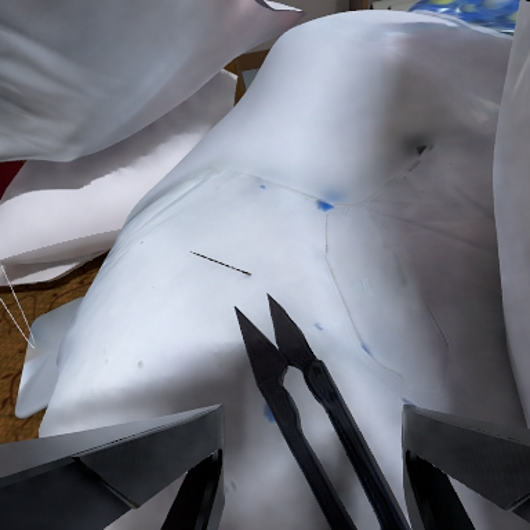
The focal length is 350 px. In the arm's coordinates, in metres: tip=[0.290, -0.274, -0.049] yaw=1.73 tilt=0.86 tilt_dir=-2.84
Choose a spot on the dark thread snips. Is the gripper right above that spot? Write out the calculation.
Dark thread snips: pixel (280, 400)
Going straight down, the gripper lands at: (329, 478)
Offset right in the picture ≈ -0.017 m
Offset up in the picture ≈ 0.025 m
Picture right, in the arm's axes = (cos(yaw), sin(yaw)) = (cos(1.73), sin(1.73)) = (-0.159, 0.987)
Picture up, in the arm's axes = (-sin(yaw), cos(yaw)) = (-0.987, -0.159)
Move = offset right * picture right + offset up * picture up = -0.017 * (-0.159, 0.987) + 0.025 * (-0.987, -0.159) = (-0.022, -0.021) m
New position = tip + move = (0.290, -0.274) + (-0.022, -0.021) = (0.268, -0.295) m
Distance to move = sqrt((-0.022)^2 + (-0.021)^2) = 0.030 m
Lined up (within 0.02 m)? 0.030 >= 0.02, so no
